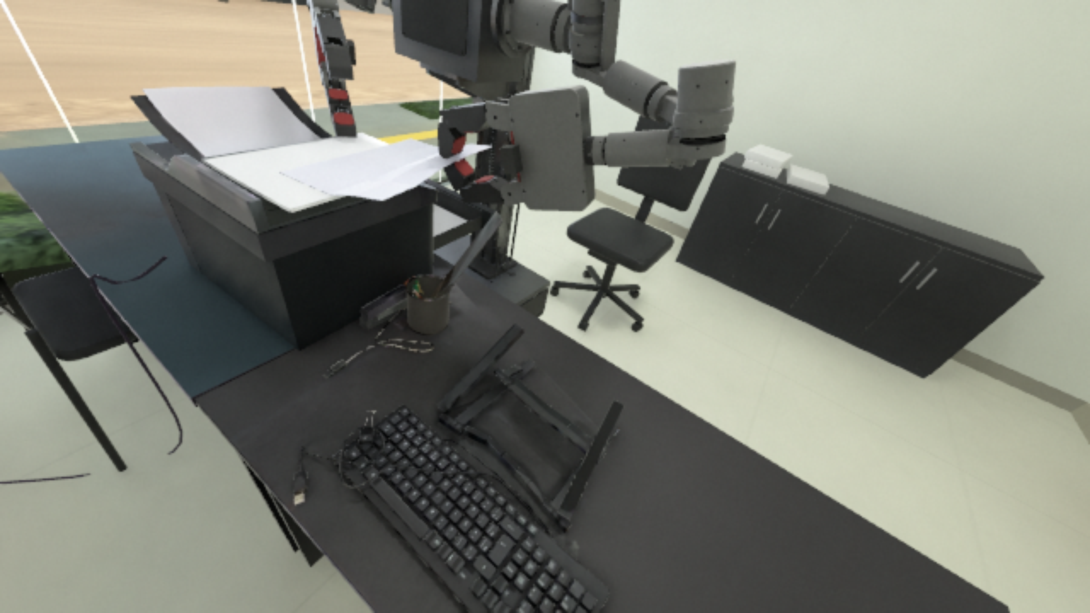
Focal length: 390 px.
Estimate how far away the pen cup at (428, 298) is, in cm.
84.4
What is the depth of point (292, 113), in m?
0.838
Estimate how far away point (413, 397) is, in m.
0.712
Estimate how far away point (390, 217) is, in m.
0.783
